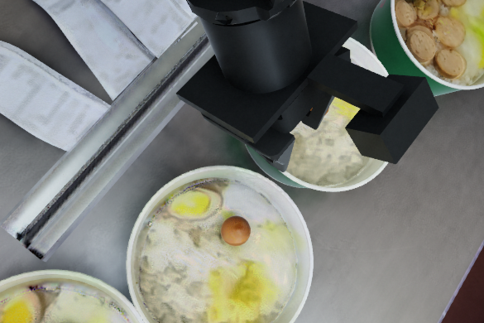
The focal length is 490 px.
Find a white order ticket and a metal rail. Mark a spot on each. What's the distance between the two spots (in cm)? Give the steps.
White order ticket: pixel (26, 87), depth ≈ 44.9 cm
Metal rail: pixel (103, 151), depth ≈ 45.1 cm
Difference across the image ≈ 9.2 cm
Depth difference = 45.1 − 44.9 = 0.2 cm
Distance = √(difference across the image² + depth difference²) = √(9.2² + 0.2²) = 9.2 cm
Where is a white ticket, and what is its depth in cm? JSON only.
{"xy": [106, 44], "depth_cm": 48.5}
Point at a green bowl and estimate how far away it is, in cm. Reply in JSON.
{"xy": [402, 62], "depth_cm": 54.1}
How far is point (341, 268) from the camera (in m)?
0.52
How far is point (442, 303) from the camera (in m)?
0.55
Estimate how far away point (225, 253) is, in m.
0.44
